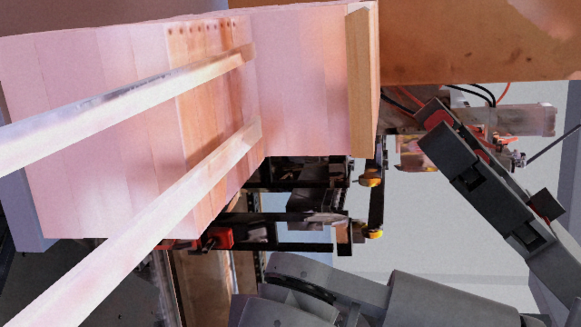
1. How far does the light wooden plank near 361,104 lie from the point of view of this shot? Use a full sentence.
The range from the camera to the light wooden plank near 361,104 is 61.0 cm.
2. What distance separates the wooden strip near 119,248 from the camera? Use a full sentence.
The distance between the lens and the wooden strip near 119,248 is 29.9 cm.
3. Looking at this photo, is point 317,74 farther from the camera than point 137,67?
yes
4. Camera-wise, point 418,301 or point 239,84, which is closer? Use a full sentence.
Point 418,301 and point 239,84 differ in depth, and the closer of them is point 418,301.
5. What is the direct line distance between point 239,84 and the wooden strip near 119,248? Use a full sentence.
A string stretched from point 239,84 to the wooden strip near 119,248 would measure 29.6 cm.
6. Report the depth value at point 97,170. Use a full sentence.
The camera is separated from point 97,170 by 42.8 cm.
